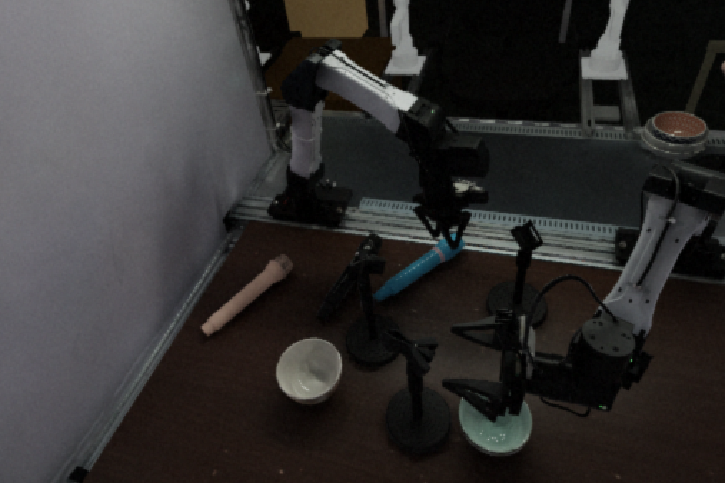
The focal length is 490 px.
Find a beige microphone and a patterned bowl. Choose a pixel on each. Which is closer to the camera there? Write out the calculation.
Beige microphone: at (233, 305), depth ≈ 102.0 cm
Patterned bowl: at (682, 132), depth ≈ 122.6 cm
Depths: 102.0 < 122.6
Closer to the camera: beige microphone
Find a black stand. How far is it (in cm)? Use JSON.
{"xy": [371, 350], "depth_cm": 91.3}
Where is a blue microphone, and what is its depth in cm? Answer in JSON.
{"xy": [438, 250], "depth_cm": 104.6}
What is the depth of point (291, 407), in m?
0.869
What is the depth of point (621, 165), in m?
1.225
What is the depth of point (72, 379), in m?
0.867
